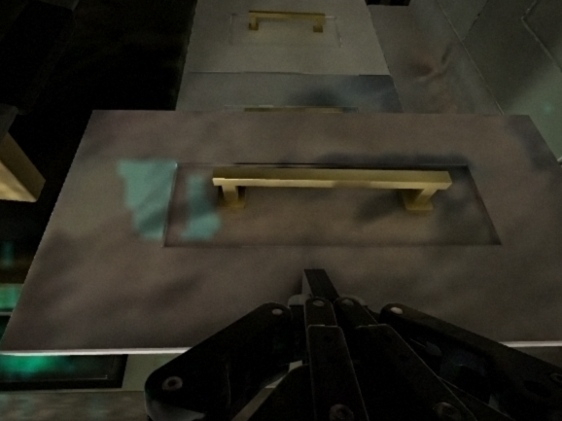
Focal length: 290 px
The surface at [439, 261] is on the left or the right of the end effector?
Right
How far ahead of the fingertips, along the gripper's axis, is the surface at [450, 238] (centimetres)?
Approximately 2.8 centimetres
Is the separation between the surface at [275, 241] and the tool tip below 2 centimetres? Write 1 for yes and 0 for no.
0
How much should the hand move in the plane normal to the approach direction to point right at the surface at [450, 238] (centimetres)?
Right 9.9 centimetres and up 1.7 centimetres
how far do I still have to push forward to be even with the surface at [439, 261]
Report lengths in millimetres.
Approximately 14 millimetres
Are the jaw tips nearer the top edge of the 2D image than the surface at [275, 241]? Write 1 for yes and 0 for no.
0
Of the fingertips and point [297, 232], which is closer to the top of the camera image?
Point [297, 232]
